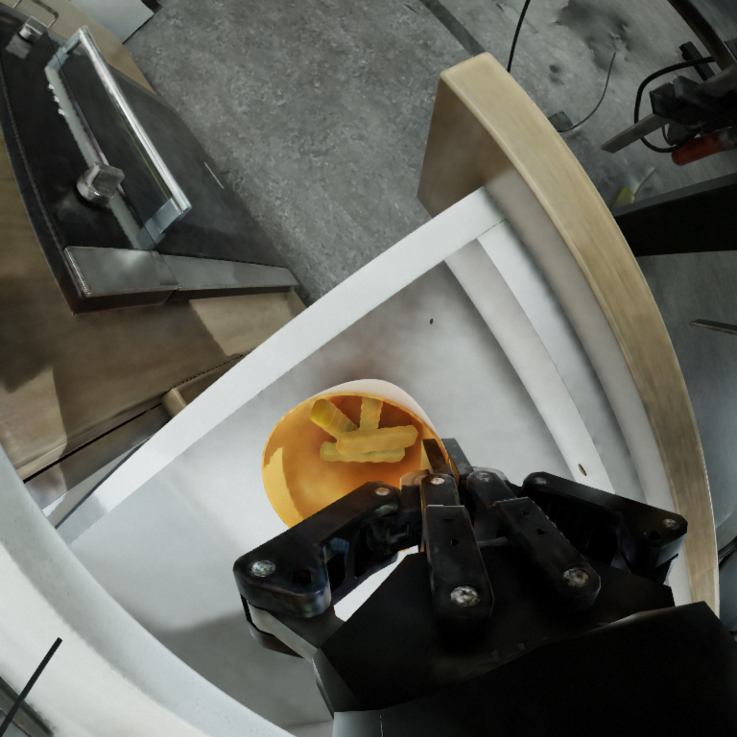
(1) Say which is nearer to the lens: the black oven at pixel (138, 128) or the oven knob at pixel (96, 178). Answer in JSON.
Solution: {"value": "oven knob"}
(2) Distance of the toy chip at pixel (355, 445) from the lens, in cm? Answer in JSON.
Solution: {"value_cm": 18.4}
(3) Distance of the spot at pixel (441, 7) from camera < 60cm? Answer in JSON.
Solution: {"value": false}
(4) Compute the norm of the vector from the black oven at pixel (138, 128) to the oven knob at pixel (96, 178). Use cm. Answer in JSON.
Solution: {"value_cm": 15.0}
